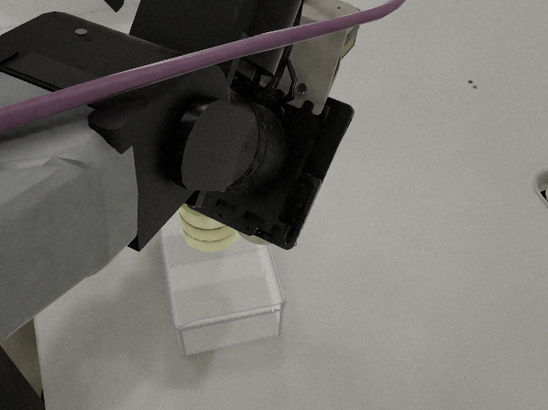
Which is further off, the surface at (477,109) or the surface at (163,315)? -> surface at (477,109)
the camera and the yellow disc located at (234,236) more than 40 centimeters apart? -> Yes
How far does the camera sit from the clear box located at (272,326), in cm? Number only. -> 57.5
